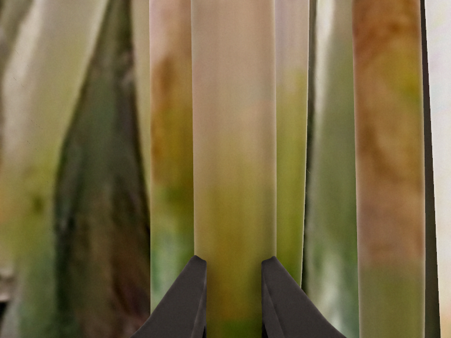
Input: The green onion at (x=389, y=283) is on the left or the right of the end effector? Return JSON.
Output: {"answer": "right"}
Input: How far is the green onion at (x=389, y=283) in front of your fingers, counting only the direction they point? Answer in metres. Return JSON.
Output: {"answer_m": 0.010}
